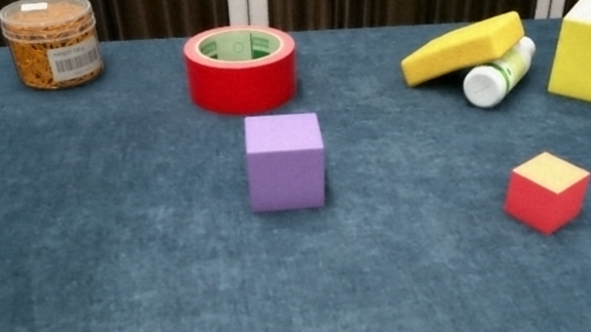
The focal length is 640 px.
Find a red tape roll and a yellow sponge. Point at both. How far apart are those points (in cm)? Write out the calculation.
Red tape roll: pixel (237, 86), depth ~ 55.4 cm
Yellow sponge: pixel (499, 30), depth ~ 55.6 cm
Offset across the image ~ 23.3 cm
Depth offset = 55.6 - 55.4 = 0.2 cm
Straight-line distance = sqrt(offset across the image**2 + depth offset**2) = sqrt(23.3**2 + 0.2**2) = 23.3 cm
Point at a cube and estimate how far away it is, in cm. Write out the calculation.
Location: (549, 180)
Edge pixels: (529, 225), (560, 160)
Apparent size = sqrt((560 - 529)**2 + (225 - 160)**2) = 72 px
Real size ~ 5.0 cm
Depth = focal length * real size / apparent size = 640 * 5.0 / 72 = 44.4 cm
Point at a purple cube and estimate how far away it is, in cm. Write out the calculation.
Location: (292, 178)
Edge pixels: (282, 114), (289, 209)
Apparent size = sqrt((289 - 282)**2 + (209 - 114)**2) = 95 px
Real size ~ 6.9 cm
Depth = focal length * real size / apparent size = 640 * 6.9 / 95 = 46.5 cm
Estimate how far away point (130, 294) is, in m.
0.386
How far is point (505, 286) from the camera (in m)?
0.391
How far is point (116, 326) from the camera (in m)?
0.365
